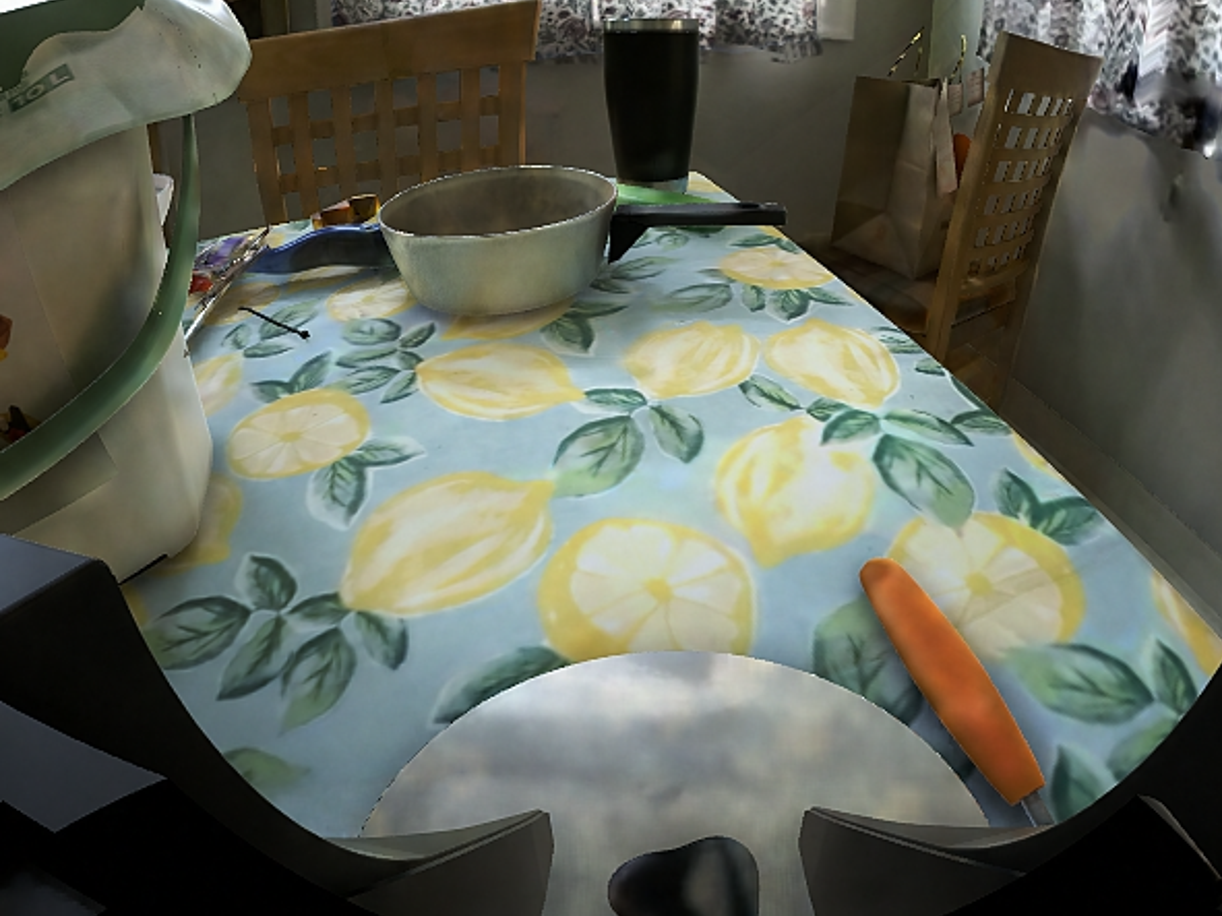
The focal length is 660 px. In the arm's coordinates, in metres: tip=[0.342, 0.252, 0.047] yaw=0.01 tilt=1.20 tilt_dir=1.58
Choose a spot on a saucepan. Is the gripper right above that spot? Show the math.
Saucepan: at (528, 263)
Spot straight below the gripper: (675, 855)
Error right in the image ≈ -0.079 m
Error up in the image ≈ 0.301 m
Image right, in the arm's axes = (cos(yaw), sin(yaw)) = (cos(0.01), sin(0.01)) = (1.000, 0.010)
Image up, in the arm's axes = (-sin(yaw), cos(yaw)) = (-0.010, 1.000)
Move = error right × image right + error up × image up = -0.079 × (1.000, 0.010) + 0.301 × (-0.010, 1.000) = (-0.082, 0.300) m
Target = tip + move = (0.342, 0.252) + (-0.082, 0.300) = (0.260, 0.552) m
Distance to move = √((-0.082)² + 0.300²) = 0.311 m
Lined up (within 0.02 m)? 0.311 ≥ 0.02, so no
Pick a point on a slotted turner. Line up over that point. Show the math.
Slotted turner: at (929, 650)
Spot straight below the gripper: (675, 855)
Error right in the image ≈ 0.078 m
Error up in the image ≈ 0.061 m
Image right, in the arm's axes = (cos(yaw), sin(yaw)) = (cos(0.01), sin(0.01)) = (1.000, 0.010)
Image up, in the arm's axes = (-sin(yaw), cos(yaw)) = (-0.010, 1.000)
Move = error right × image right + error up × image up = 0.078 × (1.000, 0.010) + 0.061 × (-0.010, 1.000) = (0.077, 0.062) m
Target = tip + move = (0.342, 0.252) + (0.077, 0.062) = (0.419, 0.314) m
Distance to move = √(0.077² + 0.062²) = 0.099 m
Lined up to begin with (within 0.02 m)? 0.099 ≥ 0.02, so no
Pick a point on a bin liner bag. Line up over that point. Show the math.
Bin liner bag: at (56, 87)
Spot straight below the gripper: (675, 855)
Error right in the image ≈ -0.164 m
Error up in the image ≈ 0.091 m
Image right, in the arm's axes = (cos(yaw), sin(yaw)) = (cos(0.01), sin(0.01)) = (1.000, 0.010)
Image up, in the arm's axes = (-sin(yaw), cos(yaw)) = (-0.010, 1.000)
Move = error right × image right + error up × image up = -0.164 × (1.000, 0.010) + 0.091 × (-0.010, 1.000) = (-0.165, 0.089) m
Target = tip + move = (0.342, 0.252) + (-0.165, 0.089) = (0.177, 0.341) m
Distance to move = √((-0.165)² + 0.089²) = 0.187 m
Lined up to begin with (within 0.02 m)? 0.187 ≥ 0.02, so no
